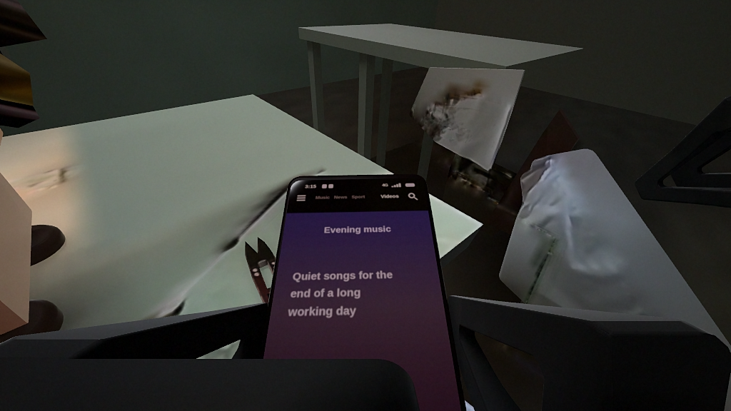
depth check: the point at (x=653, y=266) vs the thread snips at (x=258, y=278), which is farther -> The point at (x=653, y=266), by depth.
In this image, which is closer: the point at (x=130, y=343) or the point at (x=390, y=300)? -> The point at (x=130, y=343) is closer.
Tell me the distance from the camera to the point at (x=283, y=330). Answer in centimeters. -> It's about 11.3 centimeters away.
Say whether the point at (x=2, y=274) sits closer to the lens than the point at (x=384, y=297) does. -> No.
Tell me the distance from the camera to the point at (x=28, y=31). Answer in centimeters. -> 12.5 centimeters, roughly.
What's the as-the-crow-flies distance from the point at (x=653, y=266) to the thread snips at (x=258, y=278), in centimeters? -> Straight line: 76.9 centimeters.
